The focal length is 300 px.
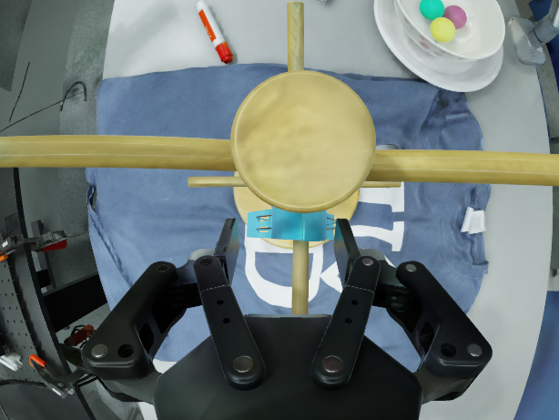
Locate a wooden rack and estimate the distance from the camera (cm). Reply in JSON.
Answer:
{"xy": [320, 139], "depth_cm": 4.4}

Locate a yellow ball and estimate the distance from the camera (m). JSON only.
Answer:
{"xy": [440, 25], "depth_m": 0.321}

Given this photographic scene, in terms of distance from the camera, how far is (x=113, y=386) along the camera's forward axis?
81 mm

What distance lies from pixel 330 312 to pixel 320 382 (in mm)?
344

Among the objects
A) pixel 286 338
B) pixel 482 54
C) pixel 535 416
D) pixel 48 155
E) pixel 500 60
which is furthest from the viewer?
pixel 535 416

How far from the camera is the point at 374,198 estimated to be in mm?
386

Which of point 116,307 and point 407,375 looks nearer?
point 407,375

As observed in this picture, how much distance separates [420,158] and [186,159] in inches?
2.39

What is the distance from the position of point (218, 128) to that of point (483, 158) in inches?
14.51

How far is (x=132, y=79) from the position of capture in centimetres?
39.1

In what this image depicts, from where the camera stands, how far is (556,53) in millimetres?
526

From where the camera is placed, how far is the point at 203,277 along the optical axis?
116 mm

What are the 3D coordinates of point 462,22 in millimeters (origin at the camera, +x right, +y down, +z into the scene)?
(267, -272, 320)

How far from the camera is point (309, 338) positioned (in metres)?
0.093

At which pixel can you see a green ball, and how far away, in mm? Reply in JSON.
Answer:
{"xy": [435, 5], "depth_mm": 315}

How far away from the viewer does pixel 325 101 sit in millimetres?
44

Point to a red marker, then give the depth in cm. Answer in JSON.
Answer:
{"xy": [203, 14], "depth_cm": 36.7}

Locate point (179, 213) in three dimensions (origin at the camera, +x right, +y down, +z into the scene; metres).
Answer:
(-0.139, 0.006, 0.403)

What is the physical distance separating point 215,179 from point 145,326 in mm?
150

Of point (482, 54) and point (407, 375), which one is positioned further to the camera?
point (482, 54)

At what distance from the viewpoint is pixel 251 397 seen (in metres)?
0.073
